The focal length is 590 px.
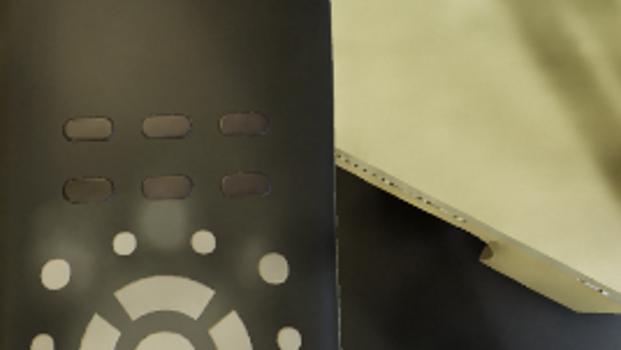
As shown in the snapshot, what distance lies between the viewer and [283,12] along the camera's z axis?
10.3 cm

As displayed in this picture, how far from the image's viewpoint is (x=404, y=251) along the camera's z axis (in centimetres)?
44.7

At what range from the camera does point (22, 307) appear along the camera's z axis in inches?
3.31

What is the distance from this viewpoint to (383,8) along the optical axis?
1.255 feet

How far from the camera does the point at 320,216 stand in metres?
0.096

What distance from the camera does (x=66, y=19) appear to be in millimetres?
96

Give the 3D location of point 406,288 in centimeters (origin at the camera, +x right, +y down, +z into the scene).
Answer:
(6.6, 8.4, 44.3)

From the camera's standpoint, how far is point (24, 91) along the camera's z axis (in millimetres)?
92

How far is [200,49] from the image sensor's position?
0.098m

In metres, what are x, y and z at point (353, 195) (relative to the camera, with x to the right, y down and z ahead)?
(0.028, 0.017, 0.448)

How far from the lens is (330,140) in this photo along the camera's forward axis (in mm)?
101

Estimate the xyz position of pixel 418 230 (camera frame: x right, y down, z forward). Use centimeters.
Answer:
(7.5, 4.2, 45.2)
